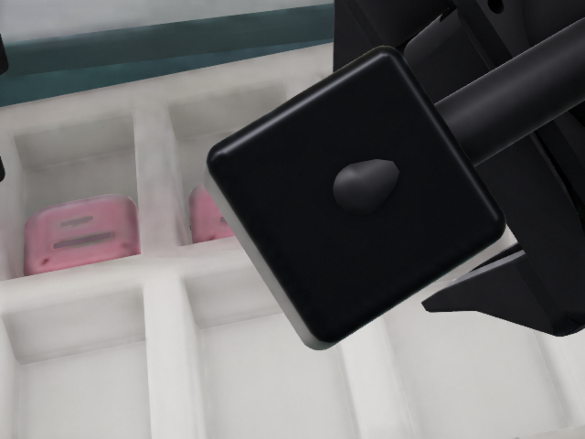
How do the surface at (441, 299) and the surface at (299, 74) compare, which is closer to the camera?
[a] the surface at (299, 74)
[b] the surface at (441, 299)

b

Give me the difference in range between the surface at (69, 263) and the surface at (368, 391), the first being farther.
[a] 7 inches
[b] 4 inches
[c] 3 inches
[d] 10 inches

b

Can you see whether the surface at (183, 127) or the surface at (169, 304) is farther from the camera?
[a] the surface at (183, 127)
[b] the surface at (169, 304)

a

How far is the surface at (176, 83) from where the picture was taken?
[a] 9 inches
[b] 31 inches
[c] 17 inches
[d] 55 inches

b

